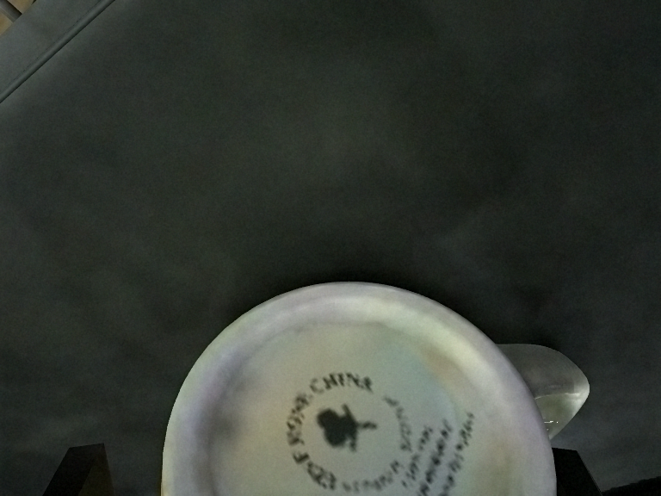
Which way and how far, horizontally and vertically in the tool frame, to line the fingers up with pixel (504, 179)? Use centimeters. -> Right by 3.5 cm, up by 5.7 cm.
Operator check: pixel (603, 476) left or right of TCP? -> Right.
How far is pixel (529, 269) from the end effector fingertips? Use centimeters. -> Roughly 6.2 cm.
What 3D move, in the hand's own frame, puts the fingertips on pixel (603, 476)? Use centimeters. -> Right by 13.5 cm, down by 12.6 cm, forward by 10.2 cm.
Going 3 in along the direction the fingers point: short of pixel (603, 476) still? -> Yes.
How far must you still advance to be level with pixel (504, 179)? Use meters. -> Roughly 0.009 m.
